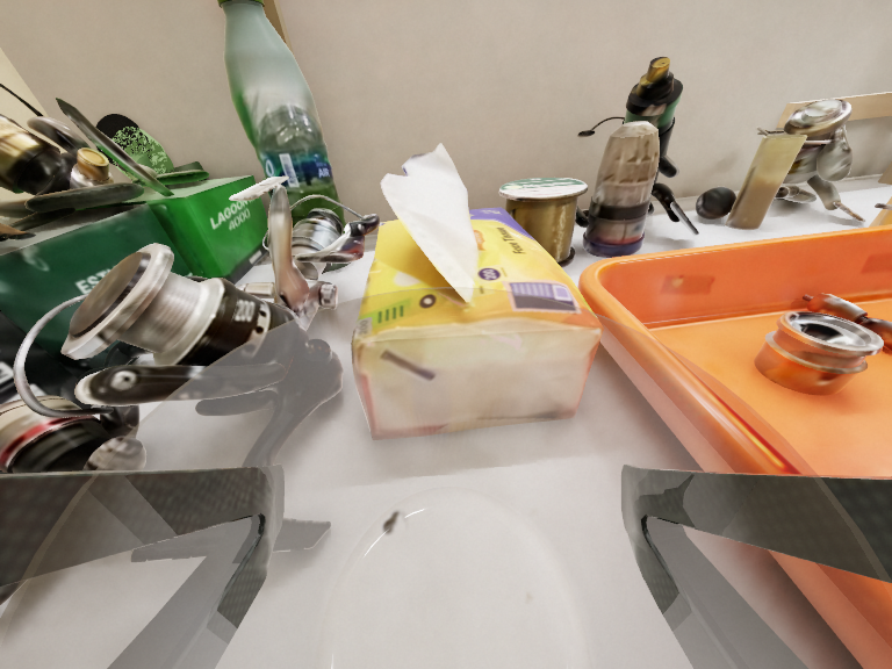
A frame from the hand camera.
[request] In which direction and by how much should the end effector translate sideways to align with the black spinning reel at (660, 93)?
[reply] Right by 0.165 metres
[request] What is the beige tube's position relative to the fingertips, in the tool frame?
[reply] Right by 0.302 metres, up by 0.184 metres and forward by 0.227 metres
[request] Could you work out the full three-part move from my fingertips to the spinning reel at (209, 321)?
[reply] Left by 0.094 metres, up by 0.043 metres and forward by 0.049 metres
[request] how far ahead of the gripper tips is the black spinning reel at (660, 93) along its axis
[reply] Approx. 0.161 metres
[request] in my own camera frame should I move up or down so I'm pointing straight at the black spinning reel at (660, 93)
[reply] Up
